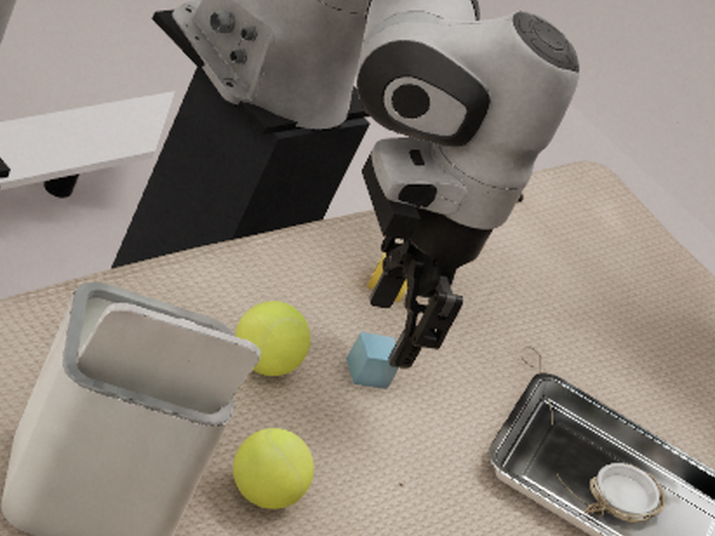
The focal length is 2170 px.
<question>Along the viewing direction, how far away is the point at [25, 77]? A rough figure will do.</question>
<answer>11 feet</answer>
<question>Along the viewing direction, how far away is the round white container at pixel [614, 488]? A rough figure will do.</question>
<answer>7 feet</answer>
<question>Along the viewing direction, how far away is the white trash bin at pixel [110, 373]? A rough figure will do.</question>
<answer>5 feet</answer>
<question>Along the viewing direction, how far away is the yellow tennis ball at pixel [260, 474]? A rough figure will do.</question>
<answer>6 feet</answer>
